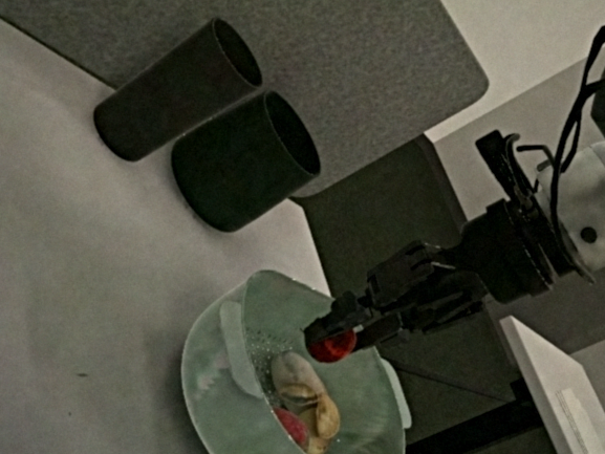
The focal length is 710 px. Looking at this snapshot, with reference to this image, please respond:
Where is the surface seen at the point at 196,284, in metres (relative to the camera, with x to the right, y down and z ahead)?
(-0.102, 0.056, 0.691)

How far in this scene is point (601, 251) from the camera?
1.678 feet

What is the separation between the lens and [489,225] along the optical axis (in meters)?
0.54

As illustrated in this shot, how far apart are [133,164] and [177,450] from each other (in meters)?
0.28

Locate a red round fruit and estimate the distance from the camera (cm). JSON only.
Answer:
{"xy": [329, 354], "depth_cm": 60.5}

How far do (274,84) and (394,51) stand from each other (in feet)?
0.47

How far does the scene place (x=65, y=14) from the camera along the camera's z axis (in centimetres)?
64.2

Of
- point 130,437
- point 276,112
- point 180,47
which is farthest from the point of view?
point 276,112

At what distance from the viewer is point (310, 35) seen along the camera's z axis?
746 mm

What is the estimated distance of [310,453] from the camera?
2.147 ft

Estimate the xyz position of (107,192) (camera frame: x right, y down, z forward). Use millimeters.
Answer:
(-173, -31, 638)

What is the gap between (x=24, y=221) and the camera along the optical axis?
1.742ft

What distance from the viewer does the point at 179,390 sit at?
591mm

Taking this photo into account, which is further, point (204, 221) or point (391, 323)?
point (204, 221)

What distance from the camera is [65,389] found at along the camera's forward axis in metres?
0.49

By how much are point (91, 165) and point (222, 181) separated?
0.455 ft

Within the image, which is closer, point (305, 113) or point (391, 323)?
point (391, 323)

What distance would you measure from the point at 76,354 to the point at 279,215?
473 mm
